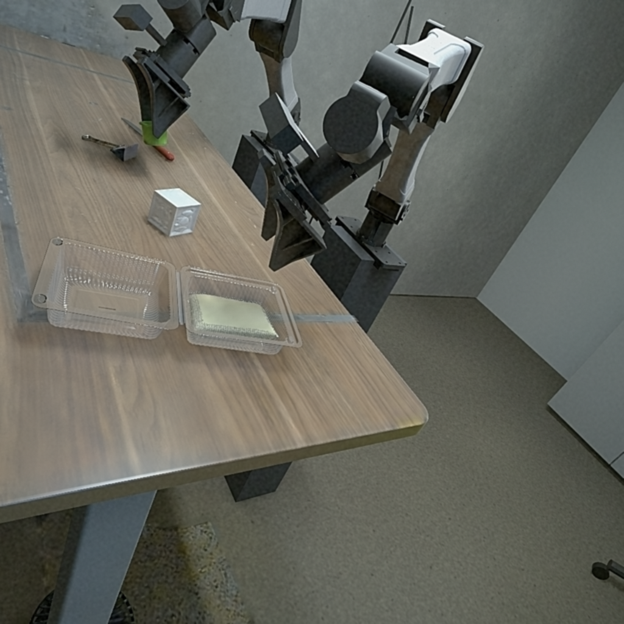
Depth to the binder clip @ x=128, y=151, please. [feet] Digits only.
Answer: 3.0
1 ft: is the clamshell container @ x=138, y=277 farther than that from the camera?
Answer: yes
Please report the distance between the lens and the white cube @ x=178, y=208. [feet] Digits only.
Answer: 2.4
